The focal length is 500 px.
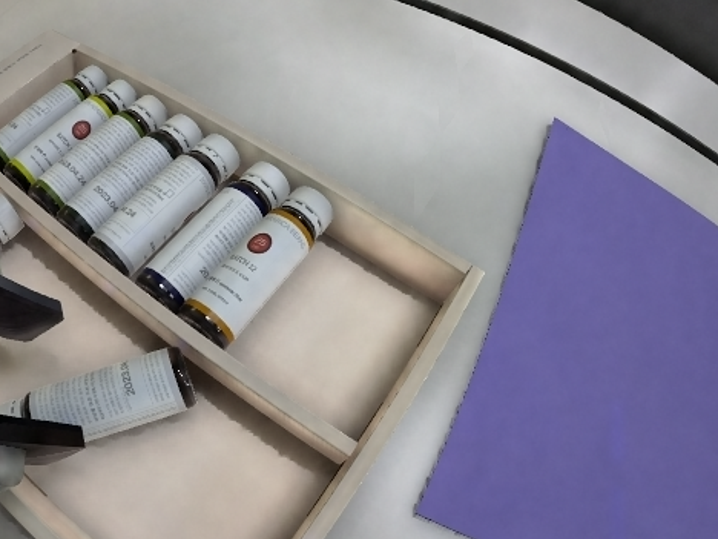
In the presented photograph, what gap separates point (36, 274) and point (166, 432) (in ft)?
0.318

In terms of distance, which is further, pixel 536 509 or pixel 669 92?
pixel 669 92

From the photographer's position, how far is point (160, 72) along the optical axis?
0.273 metres

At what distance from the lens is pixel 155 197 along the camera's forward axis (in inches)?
7.68

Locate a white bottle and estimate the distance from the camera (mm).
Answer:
(79, 400), 149 mm

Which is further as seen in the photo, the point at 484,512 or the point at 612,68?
the point at 612,68

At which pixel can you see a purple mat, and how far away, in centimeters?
(625, 458), 20.1 centimeters

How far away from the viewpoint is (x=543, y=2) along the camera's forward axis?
1.369 ft

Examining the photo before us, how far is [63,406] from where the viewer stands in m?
0.146

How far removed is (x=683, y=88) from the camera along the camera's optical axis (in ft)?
1.312

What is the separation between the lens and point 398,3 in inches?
14.06

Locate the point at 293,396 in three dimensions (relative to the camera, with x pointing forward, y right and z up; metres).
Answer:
(0.190, -0.025, -0.050)

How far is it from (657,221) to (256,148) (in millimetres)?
249

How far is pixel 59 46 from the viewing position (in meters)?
0.234

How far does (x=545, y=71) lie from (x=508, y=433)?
10.95 inches

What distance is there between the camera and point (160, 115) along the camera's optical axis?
227 mm

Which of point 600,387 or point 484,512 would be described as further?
point 600,387

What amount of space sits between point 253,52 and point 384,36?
0.095m

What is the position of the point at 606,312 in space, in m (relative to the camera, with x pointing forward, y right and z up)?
(0.240, 0.130, -0.021)
